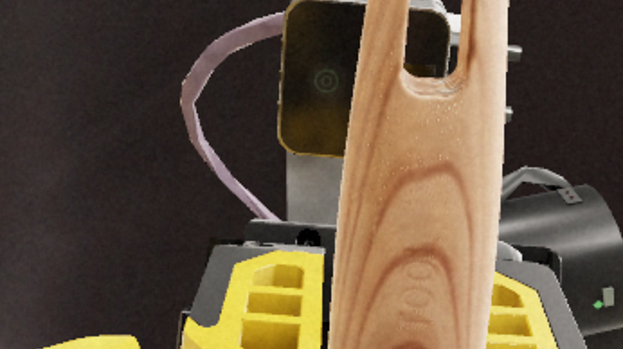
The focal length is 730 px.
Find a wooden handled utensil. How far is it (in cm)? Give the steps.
Location: (386, 346)
Endpoints: (344, 156), (502, 168)
Apparent size = sqrt((502 - 344)^2 + (168 - 156)^2) = 158 px
Physical size ≈ 2.2 cm
Depth = focal length * physical size / apparent size = 730 * 2.2 / 158 = 10.2 cm
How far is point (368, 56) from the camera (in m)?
0.096
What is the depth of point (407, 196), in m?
0.096
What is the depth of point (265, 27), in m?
0.267
